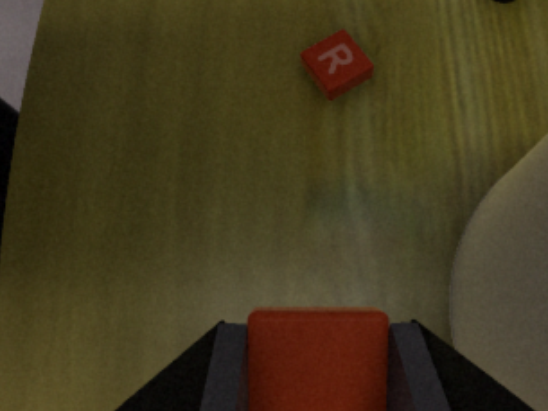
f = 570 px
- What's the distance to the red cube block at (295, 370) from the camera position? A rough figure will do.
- The red cube block at (295, 370) sits about 0.12m away.
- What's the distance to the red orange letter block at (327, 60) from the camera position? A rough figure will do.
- The red orange letter block at (327, 60) sits about 0.31m away.
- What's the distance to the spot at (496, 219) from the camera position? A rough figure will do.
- The spot at (496, 219) sits about 0.22m away.
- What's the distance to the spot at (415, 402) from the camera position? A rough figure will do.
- The spot at (415, 402) sits about 0.09m away.
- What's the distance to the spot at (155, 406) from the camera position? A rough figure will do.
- The spot at (155, 406) sits about 0.09m away.
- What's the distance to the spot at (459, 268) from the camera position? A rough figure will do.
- The spot at (459, 268) sits about 0.27m away.
